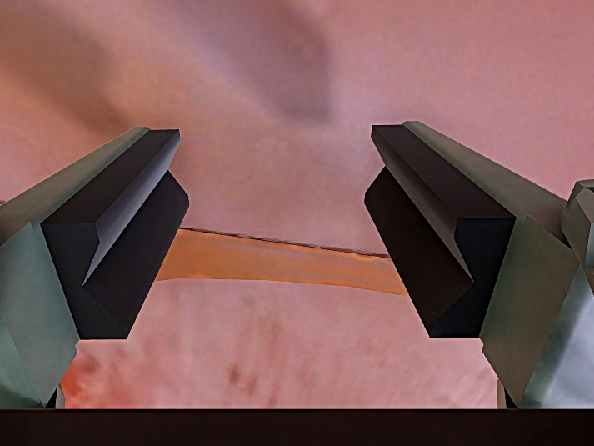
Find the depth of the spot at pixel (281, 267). 13.2 centimetres
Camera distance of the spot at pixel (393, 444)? 2.3 centimetres
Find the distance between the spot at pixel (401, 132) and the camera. 8.8 centimetres
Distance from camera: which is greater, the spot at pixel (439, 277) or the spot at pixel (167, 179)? The spot at pixel (167, 179)
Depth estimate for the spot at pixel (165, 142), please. 8.1 centimetres
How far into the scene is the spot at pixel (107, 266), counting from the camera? 5.9 centimetres
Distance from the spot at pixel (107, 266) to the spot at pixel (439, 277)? 5.4 centimetres
